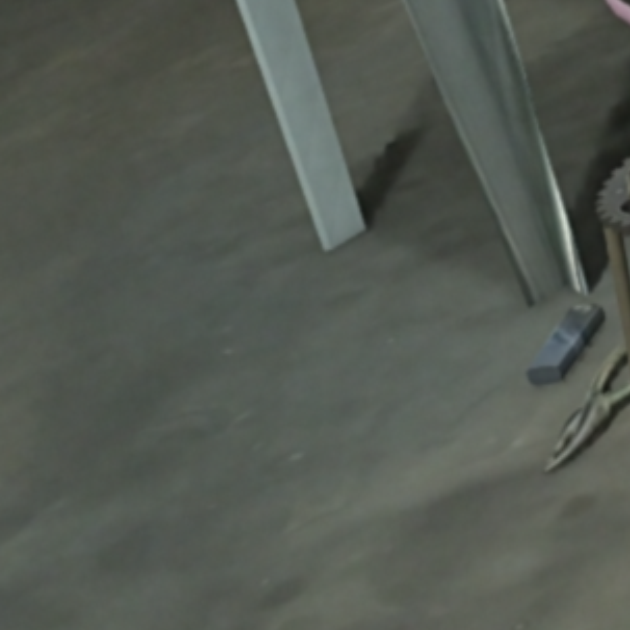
depth to the spot at (487,333): 1.89 m.
the blue-grey rectangular block at pixel (574,325) camera distance: 1.80 m.
the spot at (597,487) depth (from camera): 1.60 m.
farther from lens, the spot at (329,179) or the metal pliers at pixel (579,425): The spot at (329,179).
3D distance between the blue-grey rectangular block at pixel (574,325) and the metal pliers at pixel (579,425): 0.15 m.
the spot at (256,354) observed depth: 2.06 m.
depth at the spot at (119,437): 2.02 m.
the spot at (597,487) to the spot at (119,437) dist: 0.52 m.
